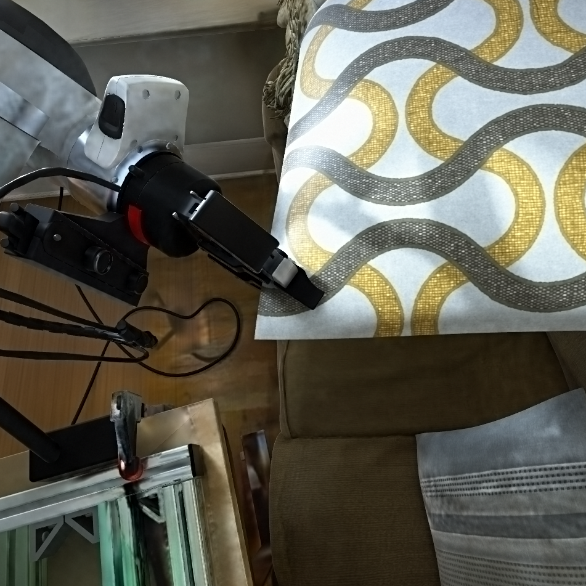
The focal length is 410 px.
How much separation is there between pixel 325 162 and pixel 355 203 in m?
0.047

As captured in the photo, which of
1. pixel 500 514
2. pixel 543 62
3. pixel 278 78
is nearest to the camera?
pixel 543 62

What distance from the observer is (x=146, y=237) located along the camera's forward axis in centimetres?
33.0

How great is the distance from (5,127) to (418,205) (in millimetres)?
290

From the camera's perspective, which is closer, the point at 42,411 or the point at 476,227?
the point at 476,227

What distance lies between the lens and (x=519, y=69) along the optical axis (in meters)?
0.300

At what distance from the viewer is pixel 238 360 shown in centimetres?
131.5

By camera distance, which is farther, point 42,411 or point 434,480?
point 42,411

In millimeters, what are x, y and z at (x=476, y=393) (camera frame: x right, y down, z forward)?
(359, 196, 784)

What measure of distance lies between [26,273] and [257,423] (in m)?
1.017

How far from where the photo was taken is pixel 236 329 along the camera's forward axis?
1.355m

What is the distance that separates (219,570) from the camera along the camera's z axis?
0.470 m

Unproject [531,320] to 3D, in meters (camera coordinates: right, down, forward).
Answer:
(0.169, 0.020, 0.285)

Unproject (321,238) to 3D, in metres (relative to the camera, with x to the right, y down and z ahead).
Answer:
(0.022, -0.041, 0.304)

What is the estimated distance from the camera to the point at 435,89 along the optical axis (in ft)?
1.019

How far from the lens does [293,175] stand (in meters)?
0.338

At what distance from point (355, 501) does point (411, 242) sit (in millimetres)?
574

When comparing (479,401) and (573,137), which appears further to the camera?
(479,401)

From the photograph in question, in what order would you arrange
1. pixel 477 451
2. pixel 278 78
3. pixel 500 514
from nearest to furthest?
pixel 500 514, pixel 477 451, pixel 278 78

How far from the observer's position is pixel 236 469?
46.76 inches

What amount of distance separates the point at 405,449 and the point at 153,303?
3.258ft

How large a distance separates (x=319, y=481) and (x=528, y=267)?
579mm

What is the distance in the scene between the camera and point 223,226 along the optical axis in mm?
274
